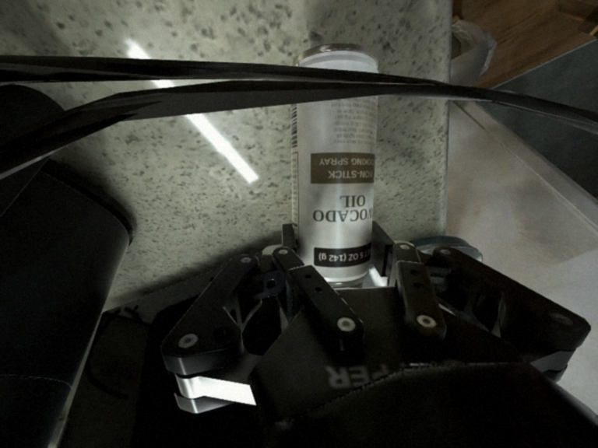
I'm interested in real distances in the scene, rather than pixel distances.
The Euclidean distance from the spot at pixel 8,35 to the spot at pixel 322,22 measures 18.7 centimeters.
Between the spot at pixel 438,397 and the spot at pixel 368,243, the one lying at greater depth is the spot at pixel 368,243.
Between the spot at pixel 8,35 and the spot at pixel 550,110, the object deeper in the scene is the spot at pixel 8,35.
